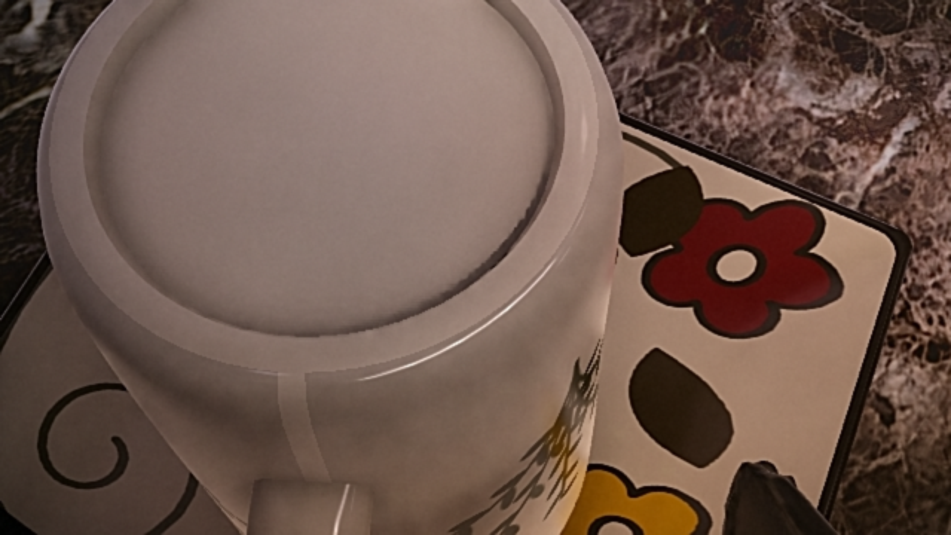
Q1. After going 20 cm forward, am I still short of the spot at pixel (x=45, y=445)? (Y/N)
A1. N

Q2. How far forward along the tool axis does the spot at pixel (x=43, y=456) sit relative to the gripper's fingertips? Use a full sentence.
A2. The forward offset of the spot at pixel (x=43, y=456) from the gripper's fingertips along the gripper's pointing direction is 8.0 cm.

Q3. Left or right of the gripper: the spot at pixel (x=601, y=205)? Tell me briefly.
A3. The spot at pixel (x=601, y=205) lies to the gripper's right.

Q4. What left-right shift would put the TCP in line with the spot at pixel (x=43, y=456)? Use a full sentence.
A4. In the left-right direction, the spot at pixel (x=43, y=456) is displaced from the claw by 9.3 cm left.

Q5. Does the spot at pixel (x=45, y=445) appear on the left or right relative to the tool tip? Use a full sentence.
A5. Relative to my fingers, the spot at pixel (x=45, y=445) is on my left.

